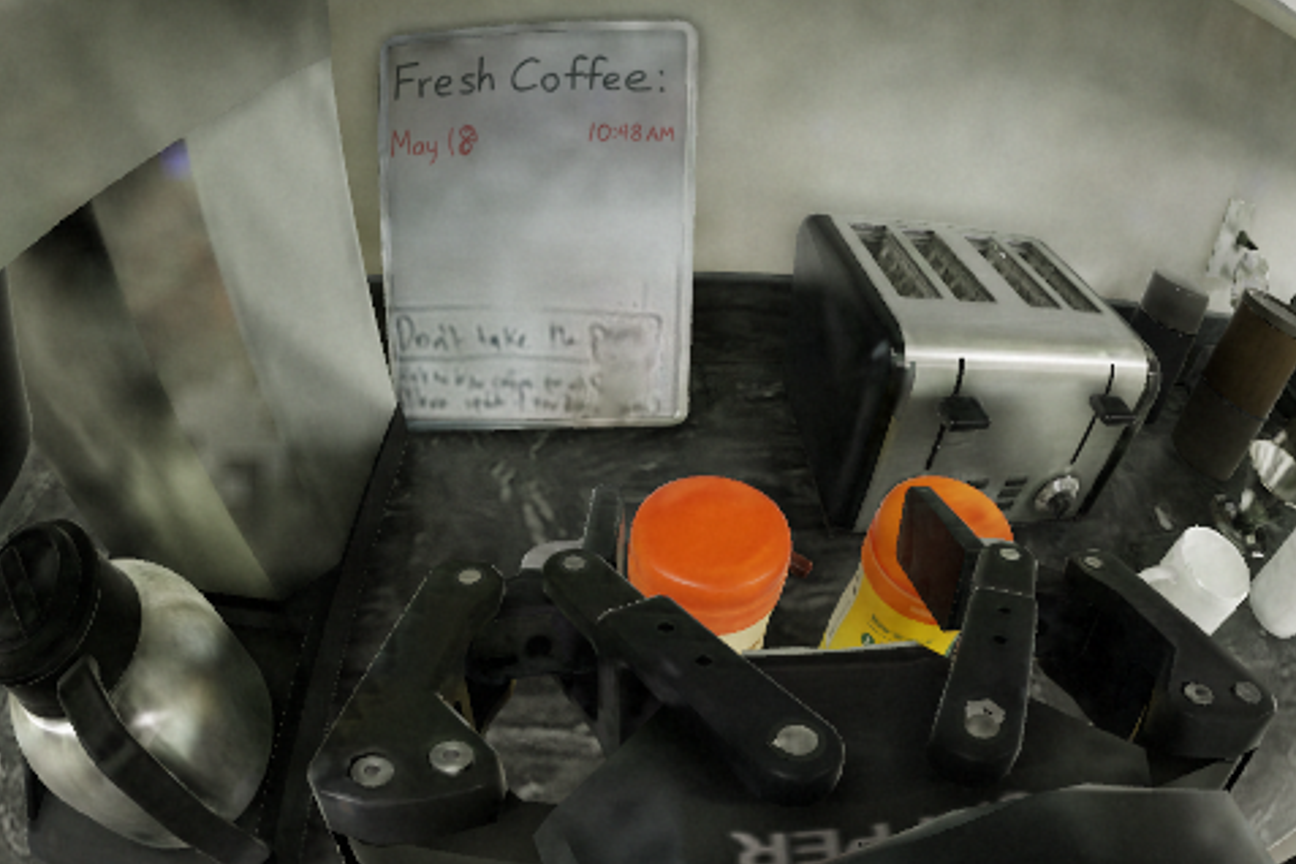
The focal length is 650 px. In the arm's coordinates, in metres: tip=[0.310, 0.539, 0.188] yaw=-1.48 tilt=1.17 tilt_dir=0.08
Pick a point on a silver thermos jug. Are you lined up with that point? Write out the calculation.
Silver thermos jug: pixel (134, 650)
Where the gripper would land if lowered straight down: (685, 797)
Gap right in the picture ≈ -0.287 m
Gap up in the picture ≈ -0.012 m, after correcting for the viewing angle (in raw pixels, the point is above the landing spot)
Picture right, in the arm's axes = (cos(yaw), sin(yaw)) = (cos(-1.48), sin(-1.48)) = (0.091, -0.996)
Picture up, in the arm's axes = (-sin(yaw), cos(yaw)) = (0.996, 0.091)
Move = gap right * picture right + gap up * picture up = -0.287 * (0.091, -0.996) + (-0.012) * (0.996, 0.091) = (-0.038, 0.285) m
New position = tip + move = (0.310, 0.539) + (-0.038, 0.285) = (0.272, 0.824) m
Length of the move = sqrt((-0.038)^2 + 0.285^2) = 0.288 m
Lined up (within 0.02 m)? 0.288 >= 0.02, so no
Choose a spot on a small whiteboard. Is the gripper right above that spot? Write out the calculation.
Small whiteboard: pixel (514, 330)
Where the gripper would land if lowered straight down: (685, 797)
Gap right in the picture ≈ -0.147 m
Gap up in the picture ≈ 0.352 m
Picture right, in the arm's axes = (cos(yaw), sin(yaw)) = (cos(-1.48), sin(-1.48)) = (0.091, -0.996)
Picture up, in the arm's axes = (-sin(yaw), cos(yaw)) = (0.996, 0.091)
Move = gap right * picture right + gap up * picture up = -0.147 * (0.091, -0.996) + 0.352 * (0.996, 0.091) = (0.337, 0.178) m
New position = tip + move = (0.310, 0.539) + (0.337, 0.178) = (0.647, 0.717) m
Length of the move = sqrt(0.337^2 + 0.178^2) = 0.381 m
Lined up (within 0.02 m)? 0.381 >= 0.02, so no
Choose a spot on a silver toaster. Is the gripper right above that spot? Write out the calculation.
Silver toaster: pixel (925, 316)
Where the gripper would land if lowered straight down: (685, 797)
Gap right in the picture ≈ 0.156 m
Gap up in the picture ≈ 0.245 m
Picture right, in the arm's axes = (cos(yaw), sin(yaw)) = (cos(-1.48), sin(-1.48)) = (0.091, -0.996)
Picture up, in the arm's axes = (-sin(yaw), cos(yaw)) = (0.996, 0.091)
Move = gap right * picture right + gap up * picture up = 0.156 * (0.091, -0.996) + 0.245 * (0.996, 0.091) = (0.258, -0.133) m
New position = tip + move = (0.310, 0.539) + (0.258, -0.133) = (0.568, 0.406) m
Length of the move = sqrt(0.258^2 + (-0.133)^2) = 0.290 m
Lined up (within 0.02 m)? 0.290 >= 0.02, so no
